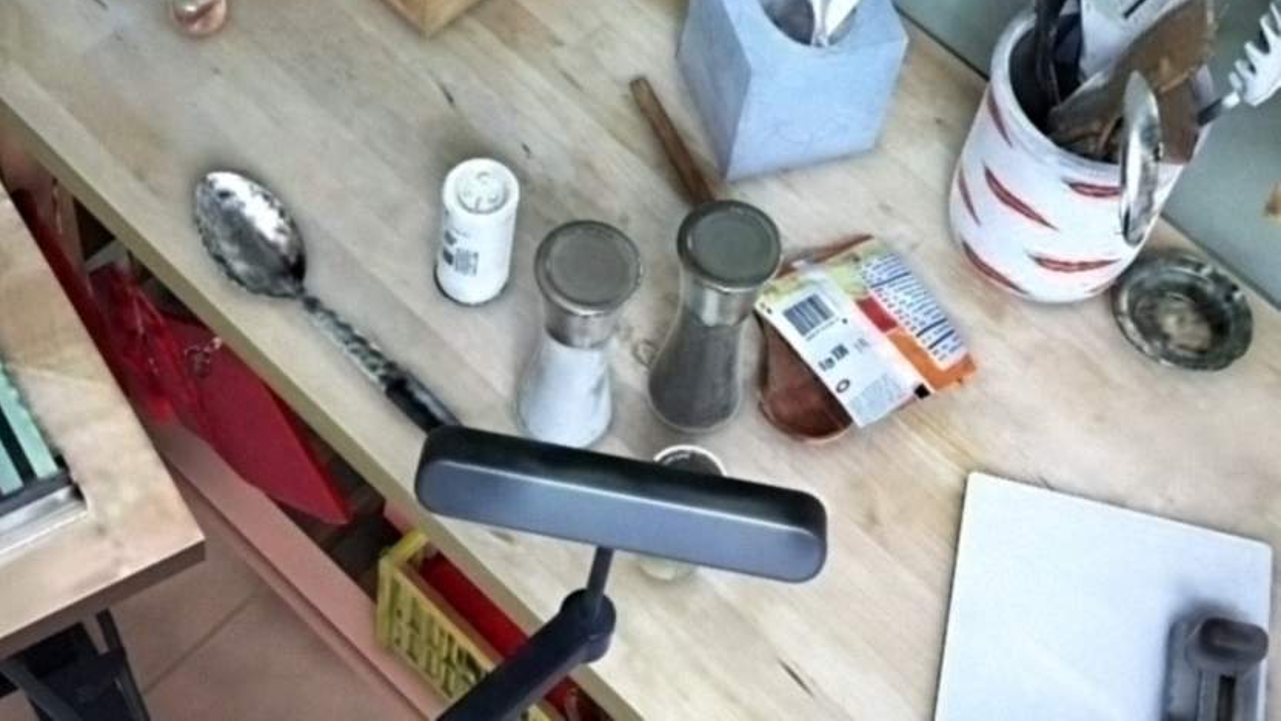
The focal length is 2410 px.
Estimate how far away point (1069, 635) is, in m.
1.511
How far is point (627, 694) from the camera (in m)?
1.484
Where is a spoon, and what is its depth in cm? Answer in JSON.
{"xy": [247, 245], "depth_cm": 163.2}
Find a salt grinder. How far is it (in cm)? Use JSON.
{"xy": [556, 387], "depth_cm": 151.8}
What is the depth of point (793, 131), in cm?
166.0
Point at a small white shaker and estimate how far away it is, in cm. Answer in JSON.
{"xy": [474, 282], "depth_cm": 160.3}
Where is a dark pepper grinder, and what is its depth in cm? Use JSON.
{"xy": [705, 385], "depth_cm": 154.3}
